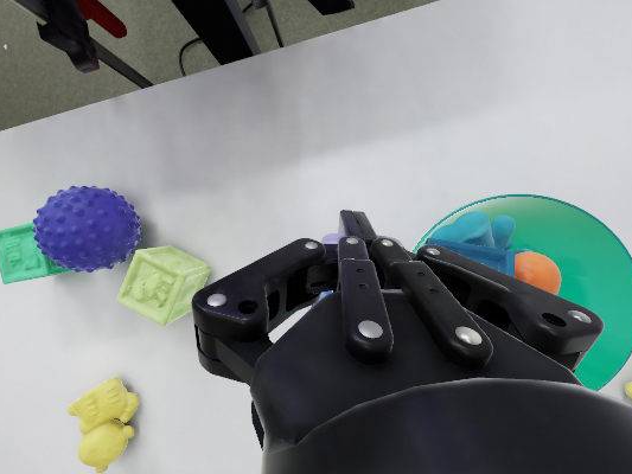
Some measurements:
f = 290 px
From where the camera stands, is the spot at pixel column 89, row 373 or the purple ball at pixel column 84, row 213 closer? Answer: The purple ball at pixel column 84, row 213
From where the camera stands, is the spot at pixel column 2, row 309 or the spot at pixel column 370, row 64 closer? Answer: The spot at pixel column 370, row 64
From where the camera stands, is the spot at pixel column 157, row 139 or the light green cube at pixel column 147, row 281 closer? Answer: The light green cube at pixel column 147, row 281
